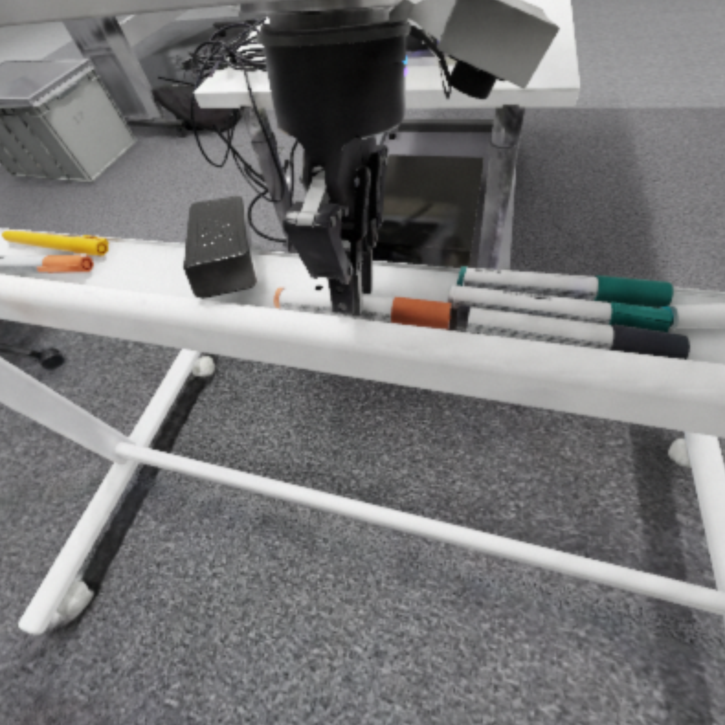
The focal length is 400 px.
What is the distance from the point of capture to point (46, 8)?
0.135 m

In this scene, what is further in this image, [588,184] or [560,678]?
[588,184]

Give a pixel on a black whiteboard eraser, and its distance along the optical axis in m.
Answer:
[226,224], 0.334 m

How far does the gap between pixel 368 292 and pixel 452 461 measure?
0.807 m

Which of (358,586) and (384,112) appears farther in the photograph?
(358,586)

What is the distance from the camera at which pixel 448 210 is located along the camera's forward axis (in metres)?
1.285

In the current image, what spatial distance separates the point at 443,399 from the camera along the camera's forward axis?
1.118m

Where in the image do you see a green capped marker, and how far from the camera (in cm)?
(546, 309), 27.4 cm

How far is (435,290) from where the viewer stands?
314 millimetres

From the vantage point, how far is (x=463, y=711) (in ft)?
2.688

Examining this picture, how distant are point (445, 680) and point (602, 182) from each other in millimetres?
1611

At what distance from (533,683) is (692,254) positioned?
125.4 cm

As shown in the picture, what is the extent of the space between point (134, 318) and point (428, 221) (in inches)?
43.99

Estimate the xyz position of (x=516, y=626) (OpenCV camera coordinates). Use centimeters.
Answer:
(29.9, 49.6, 86.6)

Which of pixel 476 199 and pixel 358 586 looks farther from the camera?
pixel 476 199

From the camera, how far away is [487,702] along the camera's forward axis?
2.693 ft

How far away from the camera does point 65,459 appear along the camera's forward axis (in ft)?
3.847

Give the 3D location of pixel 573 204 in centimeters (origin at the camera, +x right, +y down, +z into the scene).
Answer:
(77.4, -59.9, 142.6)

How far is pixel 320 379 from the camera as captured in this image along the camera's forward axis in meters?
1.197
